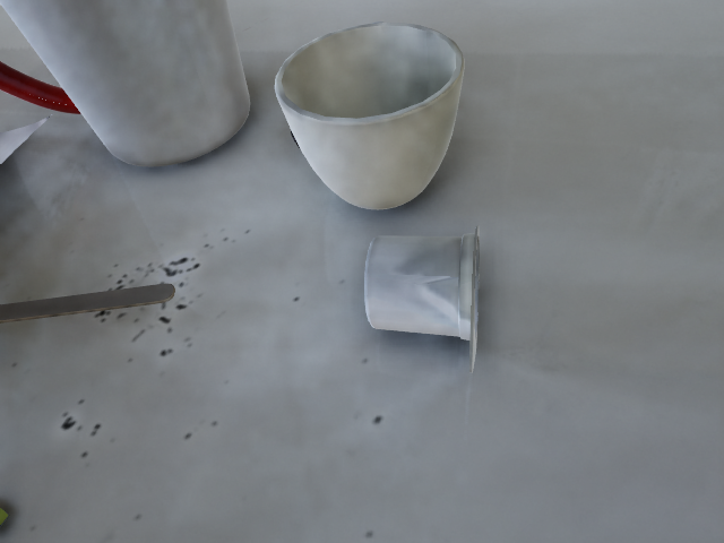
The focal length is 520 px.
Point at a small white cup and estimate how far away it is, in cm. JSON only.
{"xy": [386, 92], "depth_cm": 20.9}
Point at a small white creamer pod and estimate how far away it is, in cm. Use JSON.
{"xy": [446, 265], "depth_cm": 14.2}
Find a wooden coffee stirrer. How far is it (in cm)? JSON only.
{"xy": [114, 298], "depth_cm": 13.0}
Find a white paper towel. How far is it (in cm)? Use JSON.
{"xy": [8, 146], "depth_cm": 24.7}
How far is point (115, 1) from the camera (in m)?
0.18
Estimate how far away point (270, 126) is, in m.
0.25
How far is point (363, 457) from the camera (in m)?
0.14
